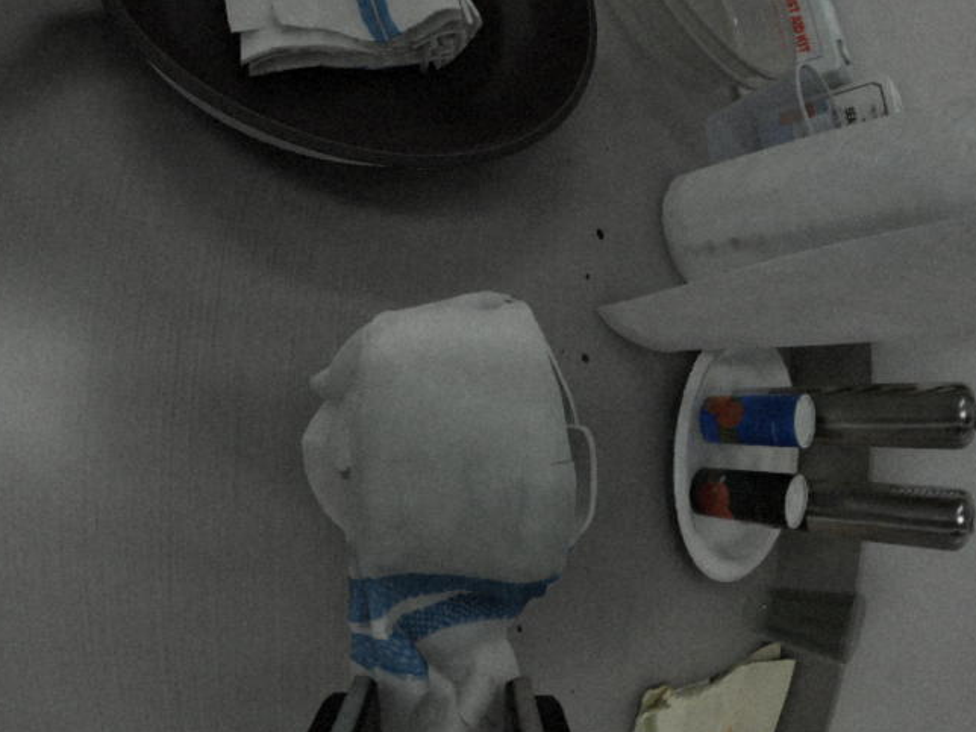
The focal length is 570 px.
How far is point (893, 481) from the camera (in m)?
0.45
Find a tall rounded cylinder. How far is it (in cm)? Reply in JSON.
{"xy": [950, 516], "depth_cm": 30.5}
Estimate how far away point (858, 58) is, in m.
0.47
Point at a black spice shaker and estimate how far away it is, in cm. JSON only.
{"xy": [737, 493], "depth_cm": 39.6}
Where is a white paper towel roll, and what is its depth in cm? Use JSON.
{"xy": [844, 202], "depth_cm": 29.4}
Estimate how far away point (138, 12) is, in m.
0.21
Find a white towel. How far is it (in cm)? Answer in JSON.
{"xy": [425, 419], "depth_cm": 11.9}
